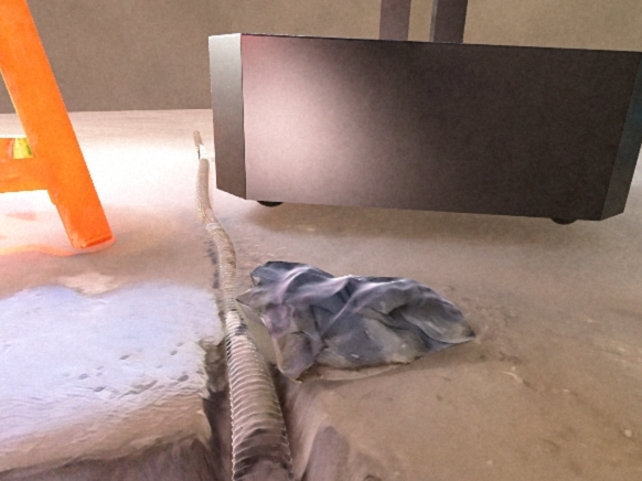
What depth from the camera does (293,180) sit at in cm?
63.2

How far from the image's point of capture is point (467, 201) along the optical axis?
0.613 meters

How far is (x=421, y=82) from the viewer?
22.65 inches

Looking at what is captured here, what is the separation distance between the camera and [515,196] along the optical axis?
60.3cm

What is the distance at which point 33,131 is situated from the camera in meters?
0.518

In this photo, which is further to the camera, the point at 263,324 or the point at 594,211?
the point at 594,211

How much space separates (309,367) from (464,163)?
1.285 ft

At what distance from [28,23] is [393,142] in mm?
419

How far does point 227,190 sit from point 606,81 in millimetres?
515

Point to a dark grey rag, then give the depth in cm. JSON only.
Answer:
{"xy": [311, 329], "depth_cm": 36.1}

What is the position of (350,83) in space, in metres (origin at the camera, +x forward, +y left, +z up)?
(0.586, -0.039, 0.196)

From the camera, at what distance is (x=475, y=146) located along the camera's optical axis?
0.590 metres

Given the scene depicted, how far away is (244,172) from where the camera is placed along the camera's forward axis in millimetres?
638

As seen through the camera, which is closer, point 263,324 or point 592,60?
point 263,324

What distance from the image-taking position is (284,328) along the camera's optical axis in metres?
0.359

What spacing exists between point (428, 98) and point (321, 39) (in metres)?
0.150

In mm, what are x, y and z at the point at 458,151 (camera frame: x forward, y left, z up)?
(595, -180, 115)

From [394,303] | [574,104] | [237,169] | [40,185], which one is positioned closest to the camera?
[394,303]
